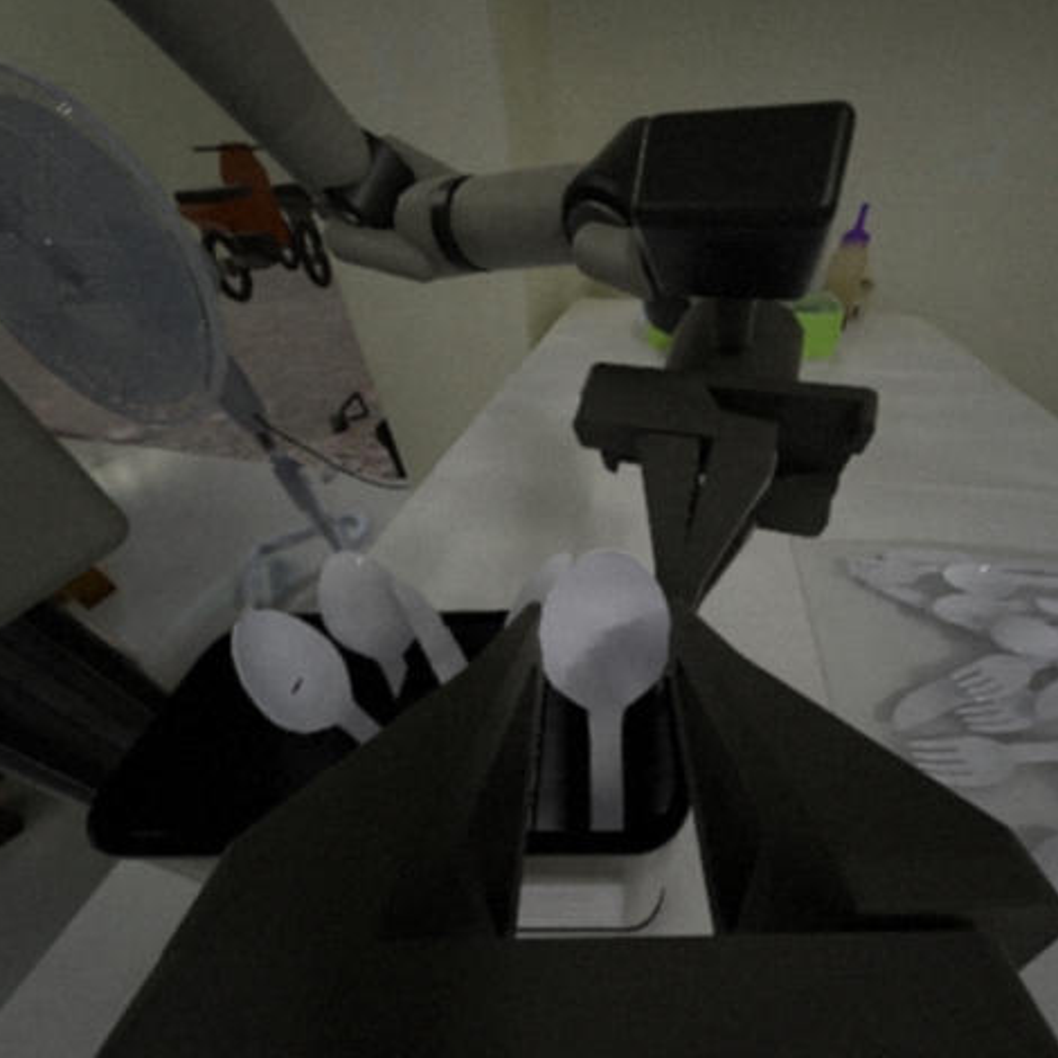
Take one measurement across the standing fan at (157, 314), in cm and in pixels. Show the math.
Physical span ≈ 31.1 cm
Edge pixels: (71, 387), (215, 266)
Span in pixels = √((215 - 71)² + (387 - 266)²) = 188 px
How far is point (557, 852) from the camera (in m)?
0.120
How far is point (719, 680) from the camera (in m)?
0.072
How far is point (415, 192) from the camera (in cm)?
35.1
